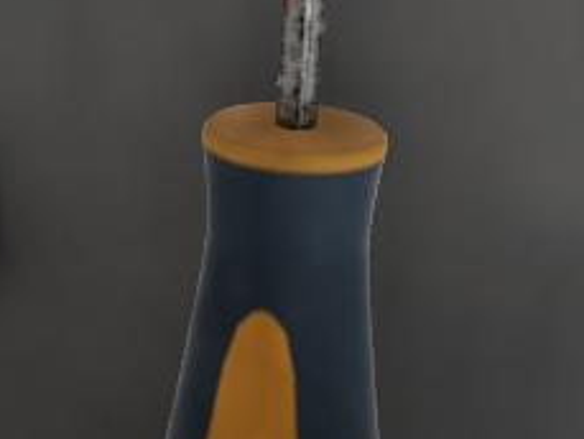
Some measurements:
Query: Can you tell me which is farther away, the spot at pixel column 309, row 391 or the spot at pixel column 575, row 292?
Result: spot at pixel column 575, row 292
Query: Estimate how far from the lens the spot at pixel column 21, row 266 is. I need it in centimetres. Leave out the unit.
Result: 23.8
Query: From the viewpoint of this shot, is the spot at pixel column 473, row 121 under 10cm away?
Result: no
Query: What's the range from the camera to the spot at pixel column 144, row 297 (centimetres)? Leave out the unit.
Result: 23.6
Query: How far away from the viewer does the spot at pixel column 6, row 121 sit (centimetres)? Leave out the unit.
Result: 22.7
Query: What's the z-distance of the spot at pixel column 467, row 299 from the camera (centimetres)? Leave out the unit.
Result: 22.5
Query: Distance between the spot at pixel column 21, row 266 and the spot at pixel column 467, row 299 please
I need it in centimetres. Leave out the unit.
Result: 8.7
Query: Tell me how far it is between the spot at pixel column 309, row 391 and the spot at pixel column 6, row 121. I need it in centimetres. Leave out the unit.
Result: 8.7
